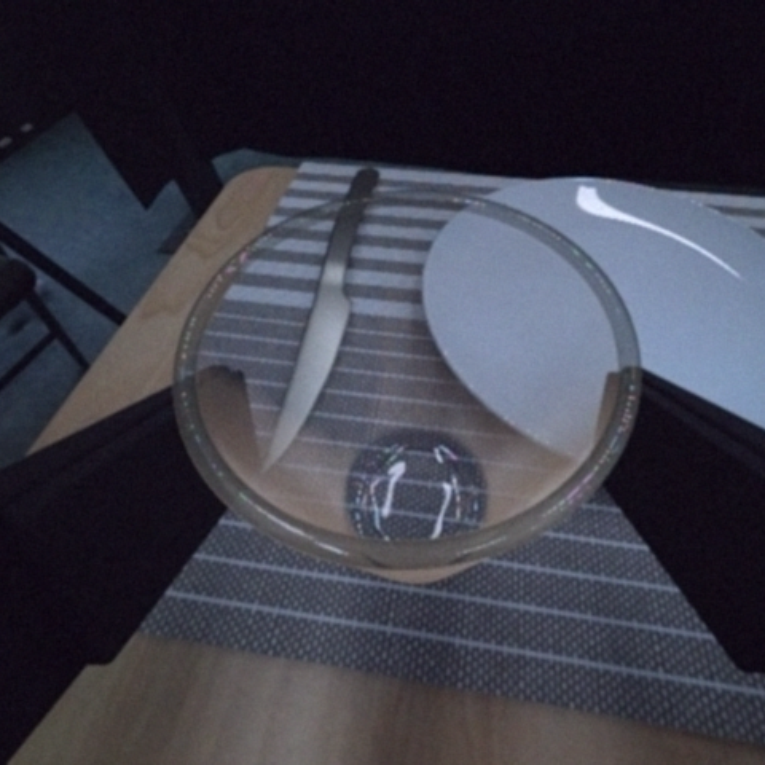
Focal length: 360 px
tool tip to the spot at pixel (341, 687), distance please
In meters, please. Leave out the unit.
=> 0.104
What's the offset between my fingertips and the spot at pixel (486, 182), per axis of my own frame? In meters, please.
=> right by 0.046, then up by 0.079, then forward by 0.238
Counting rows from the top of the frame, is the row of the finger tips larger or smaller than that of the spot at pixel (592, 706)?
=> smaller
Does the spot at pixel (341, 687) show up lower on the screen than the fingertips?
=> yes
